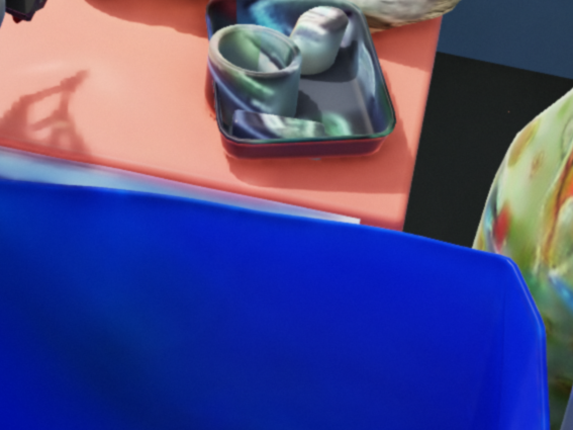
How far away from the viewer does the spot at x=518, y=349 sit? Roughly 2.37 m from the viewpoint.
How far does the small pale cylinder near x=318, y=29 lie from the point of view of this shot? It's about 2.51 m away.
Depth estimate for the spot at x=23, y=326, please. Its depth is about 2.49 m.
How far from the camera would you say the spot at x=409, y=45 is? The depth is 2.62 m.
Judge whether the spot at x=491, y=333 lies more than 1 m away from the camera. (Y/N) Y.
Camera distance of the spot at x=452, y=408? 2.53 m or so.
